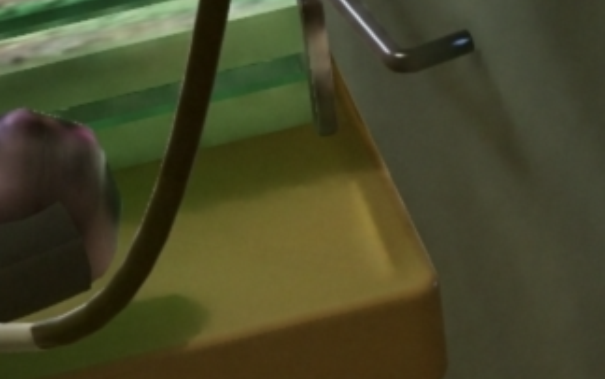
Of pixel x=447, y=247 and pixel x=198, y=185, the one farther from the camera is pixel x=447, y=247.
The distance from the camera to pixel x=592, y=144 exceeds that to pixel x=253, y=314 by 457 mm.
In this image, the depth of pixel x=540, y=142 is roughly 1601 mm.
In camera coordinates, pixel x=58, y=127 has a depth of 1074 mm.
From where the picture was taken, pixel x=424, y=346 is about 1100 mm away.
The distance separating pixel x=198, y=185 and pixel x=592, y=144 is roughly 430 mm.
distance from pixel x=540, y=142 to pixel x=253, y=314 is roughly 520 mm
